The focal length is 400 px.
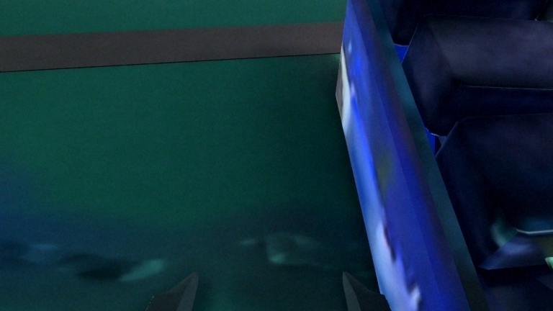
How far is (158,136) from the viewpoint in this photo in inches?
10.82

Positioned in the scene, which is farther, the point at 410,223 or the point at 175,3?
the point at 175,3

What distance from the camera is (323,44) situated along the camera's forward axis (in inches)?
13.23

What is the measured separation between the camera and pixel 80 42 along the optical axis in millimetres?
315

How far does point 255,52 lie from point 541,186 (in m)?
0.240

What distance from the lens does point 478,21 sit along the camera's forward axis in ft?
0.563

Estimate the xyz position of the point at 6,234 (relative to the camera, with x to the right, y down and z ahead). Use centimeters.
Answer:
(-15.4, 4.5, 23.0)

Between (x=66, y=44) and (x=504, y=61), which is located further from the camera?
(x=66, y=44)

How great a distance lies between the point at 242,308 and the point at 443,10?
0.584 ft

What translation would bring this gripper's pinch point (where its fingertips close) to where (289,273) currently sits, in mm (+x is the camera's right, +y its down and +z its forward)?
(10, 6, 19)

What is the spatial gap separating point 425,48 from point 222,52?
19.2 centimetres

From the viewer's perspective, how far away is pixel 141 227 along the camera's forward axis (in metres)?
0.239

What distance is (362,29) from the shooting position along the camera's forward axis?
0.203 metres

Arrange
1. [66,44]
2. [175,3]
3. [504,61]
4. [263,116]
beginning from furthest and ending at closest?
[175,3]
[66,44]
[263,116]
[504,61]

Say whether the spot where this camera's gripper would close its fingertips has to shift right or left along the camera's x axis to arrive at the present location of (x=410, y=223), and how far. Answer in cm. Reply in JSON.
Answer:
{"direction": "right", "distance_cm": 5.9}

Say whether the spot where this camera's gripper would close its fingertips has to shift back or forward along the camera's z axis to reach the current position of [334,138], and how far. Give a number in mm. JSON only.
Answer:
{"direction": "forward", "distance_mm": 73}

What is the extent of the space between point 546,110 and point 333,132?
148 millimetres

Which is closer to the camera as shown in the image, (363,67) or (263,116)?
(363,67)

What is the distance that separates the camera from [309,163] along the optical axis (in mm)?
273

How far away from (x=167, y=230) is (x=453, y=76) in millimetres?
175

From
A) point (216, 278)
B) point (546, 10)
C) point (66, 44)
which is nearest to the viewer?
point (546, 10)

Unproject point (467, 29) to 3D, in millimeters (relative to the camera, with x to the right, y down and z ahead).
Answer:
(79, -52, 166)

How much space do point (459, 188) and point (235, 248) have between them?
0.136 m

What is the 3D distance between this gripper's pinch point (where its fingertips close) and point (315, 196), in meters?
0.065

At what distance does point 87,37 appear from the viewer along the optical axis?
319mm

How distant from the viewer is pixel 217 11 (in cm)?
35.0

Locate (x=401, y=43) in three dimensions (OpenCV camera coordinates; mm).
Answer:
(58, -52, 188)
